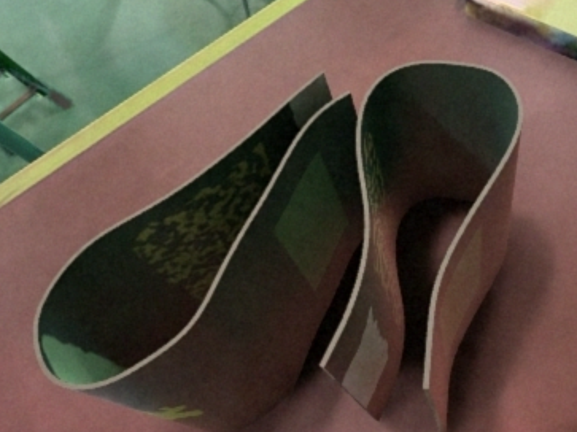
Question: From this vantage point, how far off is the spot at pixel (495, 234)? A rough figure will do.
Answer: 11 cm

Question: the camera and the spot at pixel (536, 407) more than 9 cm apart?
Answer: Yes

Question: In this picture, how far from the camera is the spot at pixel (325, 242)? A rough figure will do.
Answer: 14 cm

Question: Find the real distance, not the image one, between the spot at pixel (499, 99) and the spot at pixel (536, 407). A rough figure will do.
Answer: 8 cm

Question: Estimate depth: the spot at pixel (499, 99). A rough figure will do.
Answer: 11 cm

